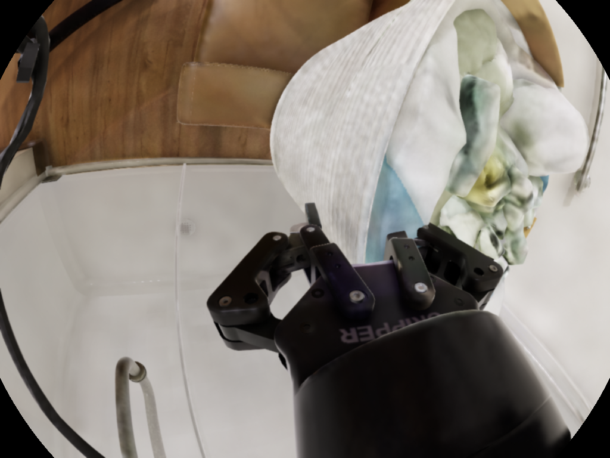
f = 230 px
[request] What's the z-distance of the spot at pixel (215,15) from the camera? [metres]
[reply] About 0.379m from the camera.
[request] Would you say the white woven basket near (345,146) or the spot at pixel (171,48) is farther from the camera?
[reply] That would be the spot at pixel (171,48).
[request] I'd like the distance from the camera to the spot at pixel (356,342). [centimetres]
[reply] 6.7cm from the camera.
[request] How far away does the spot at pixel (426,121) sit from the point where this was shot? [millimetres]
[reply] It's about 86mm away.
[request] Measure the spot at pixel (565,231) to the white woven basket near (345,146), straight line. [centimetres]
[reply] My estimate is 64.0cm.
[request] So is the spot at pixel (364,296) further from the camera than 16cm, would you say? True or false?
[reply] False
